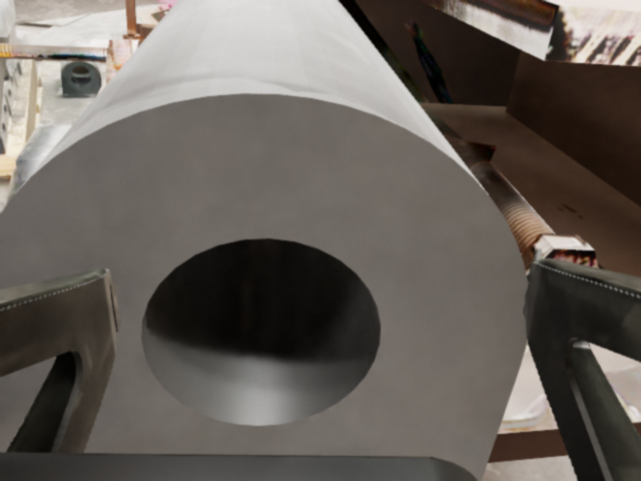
To have my jaws aim straight at the surface at (485, 439), which way in my camera view: up or down?
=> down
If I wanted my jaws lined up with the surface at (485, 439), how far would I slide sideways?
=> right: 58 mm
Distance from the end of the fingers to the surface at (293, 88), please.
=> around 60 mm
Please tell me the depth of the surface at (416, 161) as seen from the camera.
=> around 153 mm
